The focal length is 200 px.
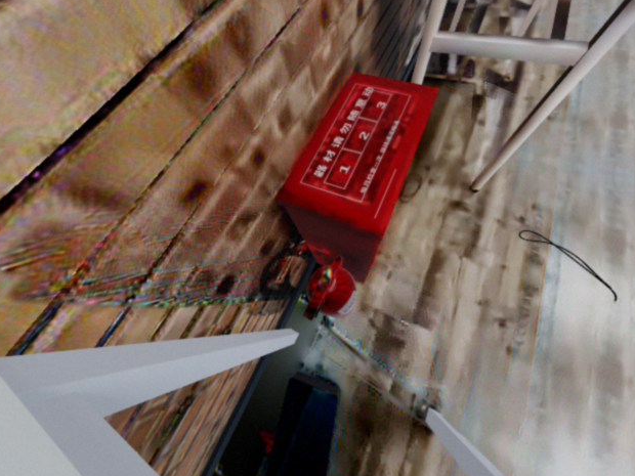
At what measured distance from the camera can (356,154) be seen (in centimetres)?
39.1

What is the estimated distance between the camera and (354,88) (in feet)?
1.489

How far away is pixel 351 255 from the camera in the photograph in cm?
52.5

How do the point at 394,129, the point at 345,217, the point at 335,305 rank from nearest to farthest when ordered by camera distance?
the point at 345,217, the point at 394,129, the point at 335,305

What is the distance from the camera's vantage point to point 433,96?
424 millimetres

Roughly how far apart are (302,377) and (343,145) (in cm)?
70.1

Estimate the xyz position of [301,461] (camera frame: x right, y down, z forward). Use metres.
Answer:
(-0.044, 0.613, 0.557)

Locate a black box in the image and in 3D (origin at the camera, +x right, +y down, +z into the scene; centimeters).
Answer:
(298, 455), at (-5.3, 60.2, 56.3)

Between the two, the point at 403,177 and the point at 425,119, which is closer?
the point at 403,177

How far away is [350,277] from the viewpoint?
0.494 metres

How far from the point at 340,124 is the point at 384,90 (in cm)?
12.8

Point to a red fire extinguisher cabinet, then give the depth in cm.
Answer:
[357,152], 39.2 cm

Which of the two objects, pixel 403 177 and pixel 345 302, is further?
pixel 345 302

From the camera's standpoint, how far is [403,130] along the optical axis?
39.9cm

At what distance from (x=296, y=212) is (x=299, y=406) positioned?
0.584m

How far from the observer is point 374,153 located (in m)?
0.386

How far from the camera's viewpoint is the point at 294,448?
56.9 cm

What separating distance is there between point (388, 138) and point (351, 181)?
0.118 meters

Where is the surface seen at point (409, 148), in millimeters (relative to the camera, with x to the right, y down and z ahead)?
(170, -165, 383)
